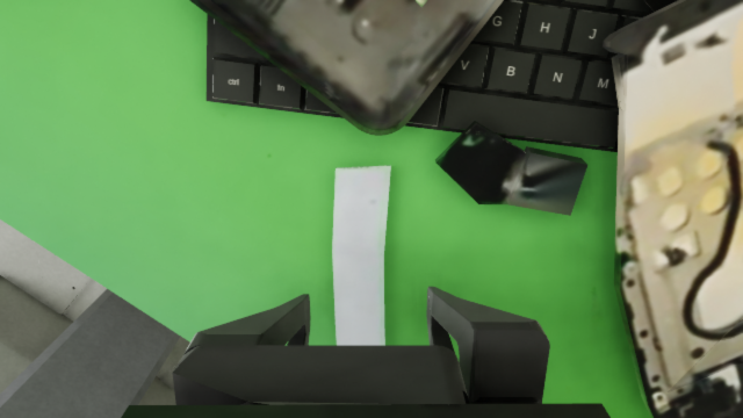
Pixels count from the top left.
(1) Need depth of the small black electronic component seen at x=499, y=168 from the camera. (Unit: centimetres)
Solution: about 19.6 centimetres
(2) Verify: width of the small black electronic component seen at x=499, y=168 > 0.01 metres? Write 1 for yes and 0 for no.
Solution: 1
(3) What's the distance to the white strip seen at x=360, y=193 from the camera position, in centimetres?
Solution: about 20.2 centimetres
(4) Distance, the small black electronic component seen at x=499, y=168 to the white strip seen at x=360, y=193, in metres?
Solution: about 0.056 metres
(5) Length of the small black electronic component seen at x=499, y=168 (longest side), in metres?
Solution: about 0.056 metres
